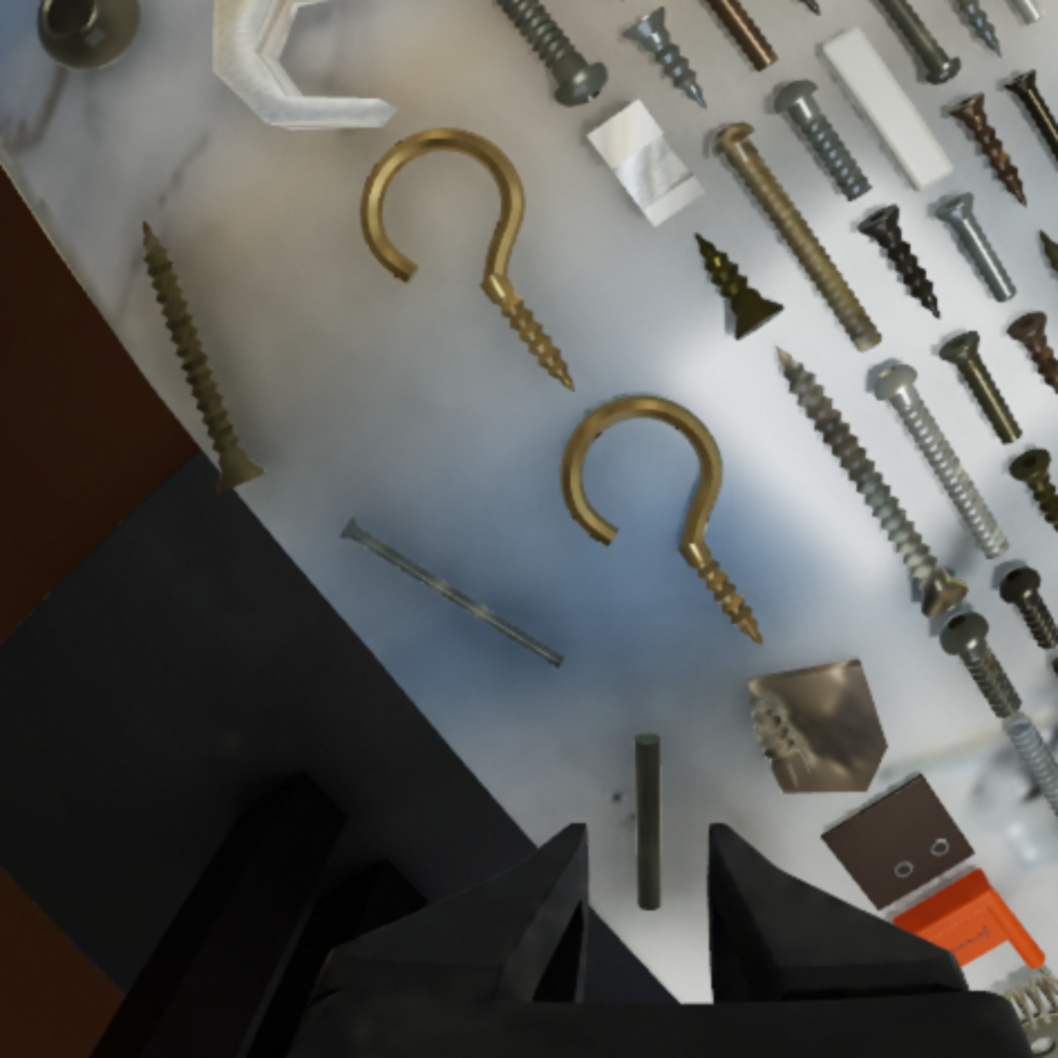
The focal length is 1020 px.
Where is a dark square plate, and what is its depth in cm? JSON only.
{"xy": [909, 833], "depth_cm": 18.2}
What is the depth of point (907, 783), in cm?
17.9
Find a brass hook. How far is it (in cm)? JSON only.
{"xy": [551, 359], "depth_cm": 15.1}
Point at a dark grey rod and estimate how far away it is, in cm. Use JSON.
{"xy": [647, 777], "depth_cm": 17.4}
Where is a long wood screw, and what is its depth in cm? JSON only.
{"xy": [817, 408], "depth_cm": 15.3}
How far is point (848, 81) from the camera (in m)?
0.137
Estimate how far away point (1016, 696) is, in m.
0.170
